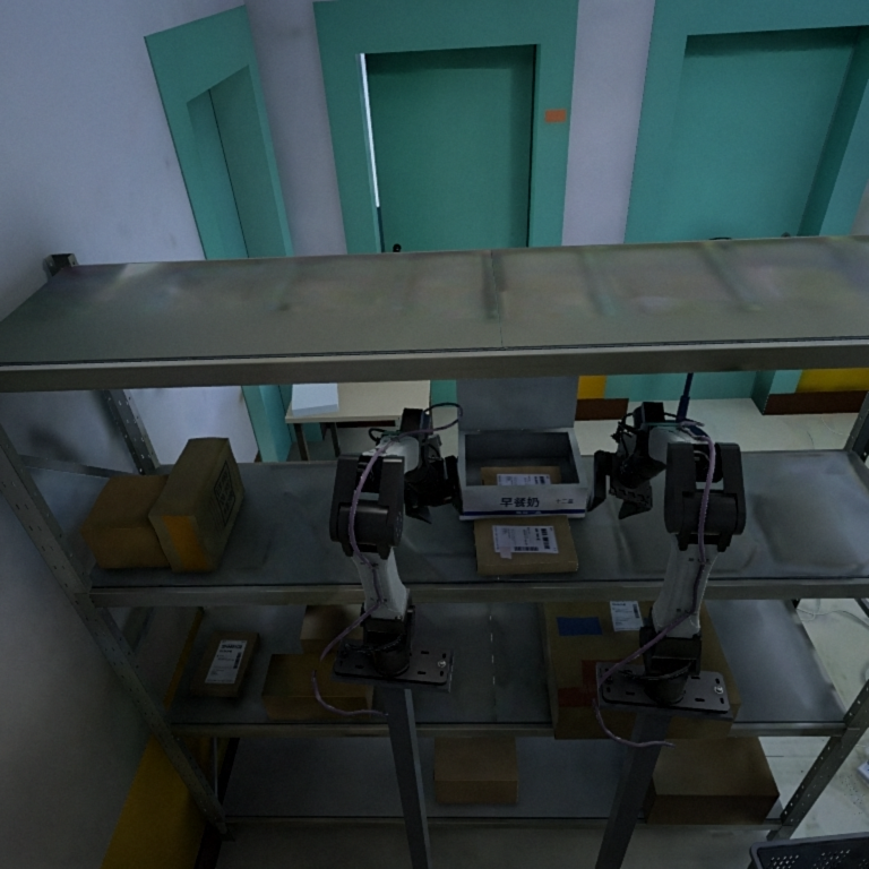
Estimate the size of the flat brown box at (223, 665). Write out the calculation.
Real size ≈ 18.2 cm
Endpoints: (213, 695), (236, 631)
Size in the image = √((236 - 213)² + (695 - 631)²) = 68 px
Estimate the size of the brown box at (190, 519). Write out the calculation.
Real size ≈ 29.5 cm
Endpoints: (172, 570), (221, 438)
Size in the image = √((221 - 172)² + (570 - 438)²) = 141 px
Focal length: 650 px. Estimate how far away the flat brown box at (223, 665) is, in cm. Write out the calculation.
Distance from the camera = focal length · real size / size in the image = 650 · 18.2 / 68 = 174.0 cm
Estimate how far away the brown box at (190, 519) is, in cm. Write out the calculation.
Distance from the camera = focal length · real size / size in the image = 650 · 29.5 / 141 = 136.0 cm
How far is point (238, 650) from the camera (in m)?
1.79
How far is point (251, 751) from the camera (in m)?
2.16
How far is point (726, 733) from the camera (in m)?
1.54
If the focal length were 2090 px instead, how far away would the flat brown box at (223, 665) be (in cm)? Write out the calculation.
Distance from the camera = focal length · real size / size in the image = 2090 · 18.2 / 68 = 559.4 cm
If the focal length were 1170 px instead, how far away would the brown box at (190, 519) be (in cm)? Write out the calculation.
Distance from the camera = focal length · real size / size in the image = 1170 · 29.5 / 141 = 244.8 cm
